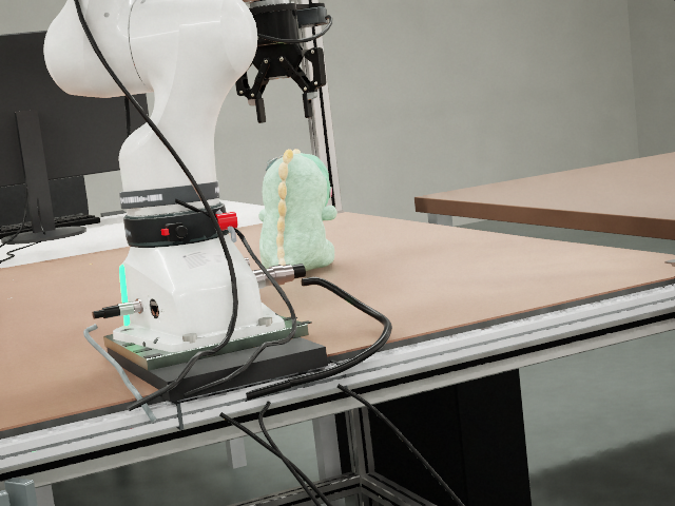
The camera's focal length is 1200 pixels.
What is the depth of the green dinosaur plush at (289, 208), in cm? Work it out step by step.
Actual span ≈ 11.3 cm
Endpoints: (264, 207), (336, 211)
Apparent span = √((336 - 264)² + (211 - 207)²) = 72 px
Distance = focal length · actual span / apparent span = 1200 · 11.3 / 72 = 188.3 cm
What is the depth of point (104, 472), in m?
3.417
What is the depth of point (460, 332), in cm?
141.2
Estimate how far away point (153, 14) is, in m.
1.346
